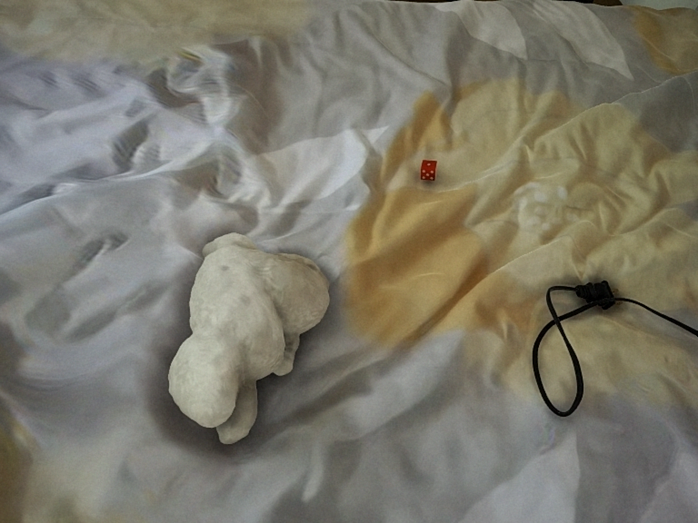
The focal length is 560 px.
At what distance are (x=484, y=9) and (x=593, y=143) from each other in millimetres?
281

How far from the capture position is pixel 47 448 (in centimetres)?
38.8

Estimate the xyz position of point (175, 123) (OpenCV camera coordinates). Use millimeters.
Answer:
(-179, -143, 580)

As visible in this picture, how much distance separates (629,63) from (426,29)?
0.273m

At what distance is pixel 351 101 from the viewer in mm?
652

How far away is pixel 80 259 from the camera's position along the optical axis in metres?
0.468

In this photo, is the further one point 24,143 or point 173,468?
point 24,143

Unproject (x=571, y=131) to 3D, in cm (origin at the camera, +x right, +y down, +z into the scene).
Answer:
(25.0, -14.7, 63.2)

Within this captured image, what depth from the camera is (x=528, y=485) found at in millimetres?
423

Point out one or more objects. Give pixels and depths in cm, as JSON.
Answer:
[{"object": "black cord", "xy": [602, 296], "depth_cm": 51.6}, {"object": "white plush toy", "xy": [211, 380], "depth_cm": 37.4}]

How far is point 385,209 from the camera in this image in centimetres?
55.7

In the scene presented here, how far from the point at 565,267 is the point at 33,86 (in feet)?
1.861

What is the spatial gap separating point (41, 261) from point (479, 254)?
1.250 feet

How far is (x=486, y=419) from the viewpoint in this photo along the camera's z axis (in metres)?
0.452

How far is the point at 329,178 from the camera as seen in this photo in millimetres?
585

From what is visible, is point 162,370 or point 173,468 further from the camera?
point 162,370

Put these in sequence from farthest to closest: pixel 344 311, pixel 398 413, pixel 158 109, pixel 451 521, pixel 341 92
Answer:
pixel 341 92 → pixel 158 109 → pixel 344 311 → pixel 398 413 → pixel 451 521

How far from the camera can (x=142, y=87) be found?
23.87 inches
